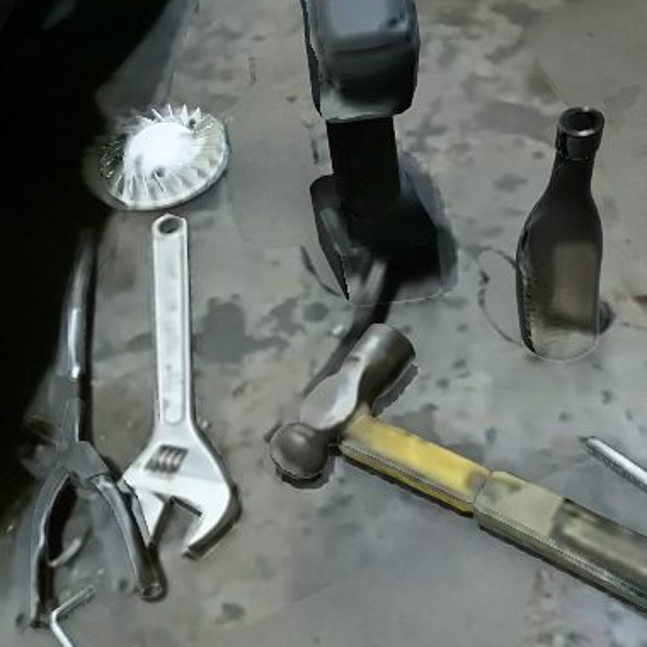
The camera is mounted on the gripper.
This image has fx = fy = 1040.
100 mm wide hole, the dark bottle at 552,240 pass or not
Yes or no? Yes.
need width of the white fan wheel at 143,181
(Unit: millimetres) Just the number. 114
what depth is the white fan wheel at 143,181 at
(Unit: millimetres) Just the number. 897
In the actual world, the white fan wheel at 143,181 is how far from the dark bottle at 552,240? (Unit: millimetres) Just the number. 378
